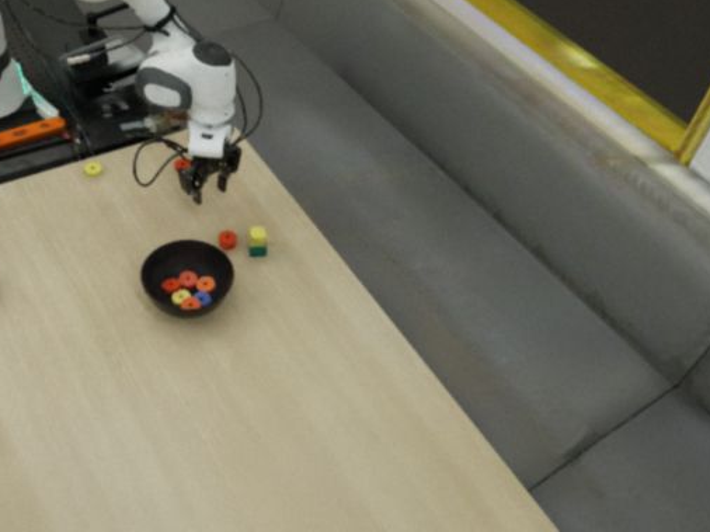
How far is the black bowl at x=222, y=273 to the spirit level at x=4, y=138? No need to be exact.

about 0.6 meters

How about the black bowl at x=222, y=273, does it exceed 0.39 meters across? (yes/no)

no

